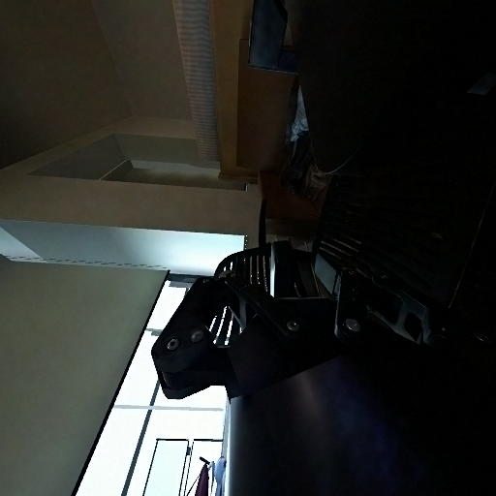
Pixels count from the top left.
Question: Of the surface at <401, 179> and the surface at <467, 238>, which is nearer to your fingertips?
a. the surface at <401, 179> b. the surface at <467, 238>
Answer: b.

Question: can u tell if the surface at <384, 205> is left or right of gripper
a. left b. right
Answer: b.

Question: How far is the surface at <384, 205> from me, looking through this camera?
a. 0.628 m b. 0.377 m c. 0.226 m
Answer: b.

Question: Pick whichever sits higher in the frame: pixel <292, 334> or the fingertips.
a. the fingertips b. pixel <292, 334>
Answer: a.

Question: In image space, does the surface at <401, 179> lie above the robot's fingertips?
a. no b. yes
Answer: b.

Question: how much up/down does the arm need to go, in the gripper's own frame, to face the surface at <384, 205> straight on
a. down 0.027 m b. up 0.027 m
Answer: b.

